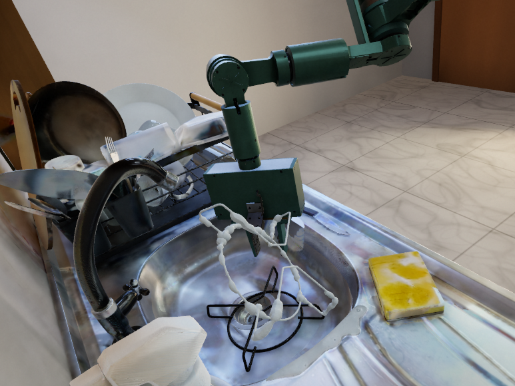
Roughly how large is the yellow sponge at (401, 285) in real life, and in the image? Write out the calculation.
True span ≈ 8.2 cm
Edges: (375, 290), (433, 281)
Apparent span = √((433 − 375)² + (290 − 281)²) = 59 px
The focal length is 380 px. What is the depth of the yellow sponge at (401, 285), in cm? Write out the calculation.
Distance from the camera = focal length × true span / apparent span = 380 × 8.2 / 59 = 52.8 cm
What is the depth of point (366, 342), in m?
0.491
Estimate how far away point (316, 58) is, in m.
0.562
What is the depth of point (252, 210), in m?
0.625
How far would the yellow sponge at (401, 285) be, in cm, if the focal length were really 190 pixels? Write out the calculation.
Distance from the camera = focal length × true span / apparent span = 190 × 8.2 / 59 = 26.4 cm
